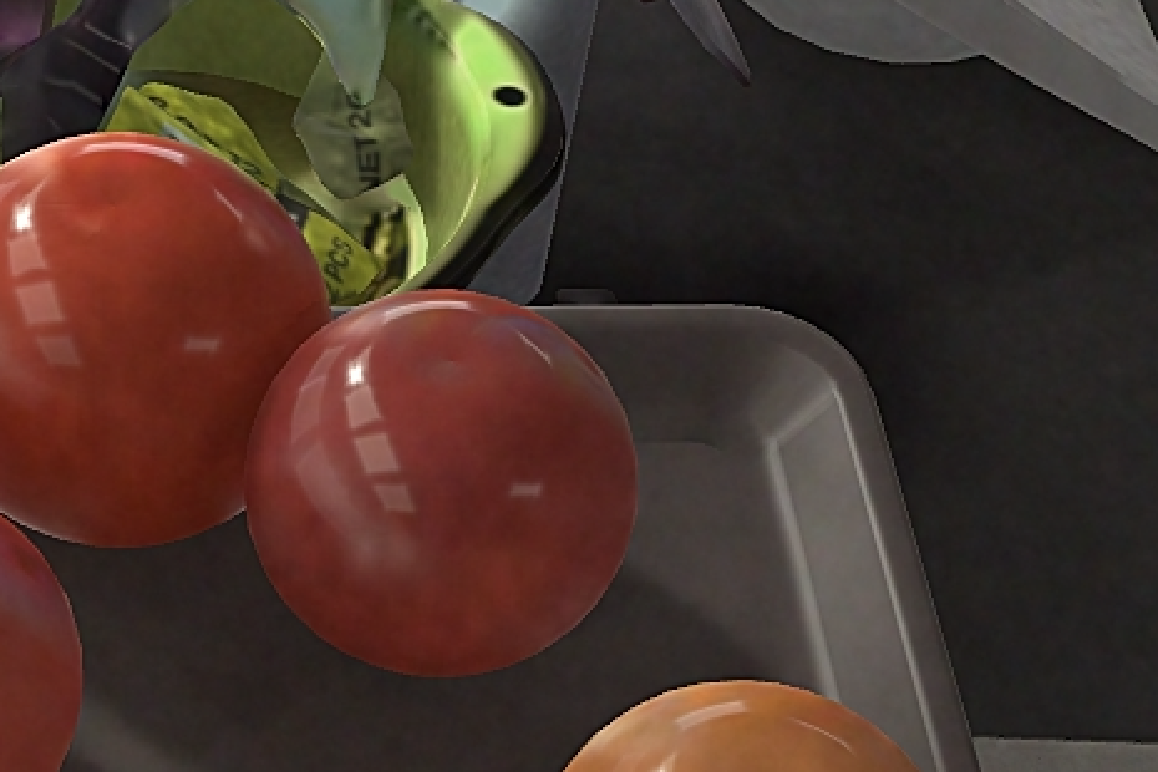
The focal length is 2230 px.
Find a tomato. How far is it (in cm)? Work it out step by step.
Location: (442, 459)
Edges: (244, 483), (636, 483)
Span in the image = 636 - 244 = 392 px
True span ≈ 4.2 cm
Depth = focal length × true span / span in the image = 2230 × 4.2 / 392 = 23.9 cm
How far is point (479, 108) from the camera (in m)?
0.79
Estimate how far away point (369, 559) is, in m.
0.23
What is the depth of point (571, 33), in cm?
87.4
